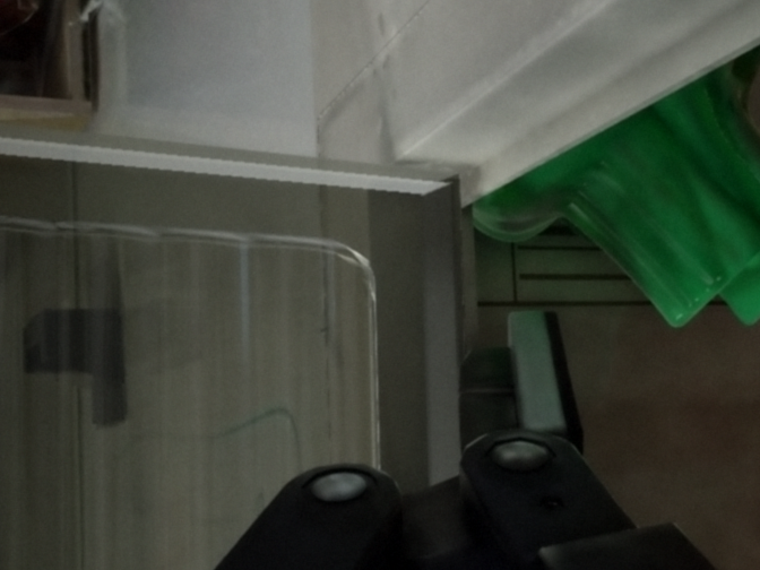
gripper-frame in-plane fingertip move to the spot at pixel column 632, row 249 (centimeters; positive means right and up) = (-0.8, 1.3)
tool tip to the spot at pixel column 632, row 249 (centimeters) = 2.1
